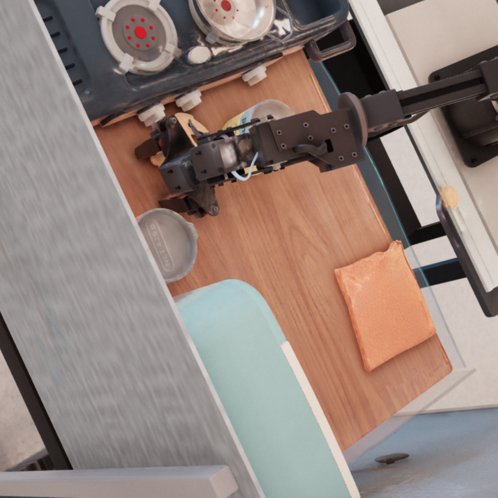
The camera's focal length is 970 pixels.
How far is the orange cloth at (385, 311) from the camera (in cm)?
103.7
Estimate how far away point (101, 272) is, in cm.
75.6
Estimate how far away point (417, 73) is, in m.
1.175
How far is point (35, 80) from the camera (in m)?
0.731
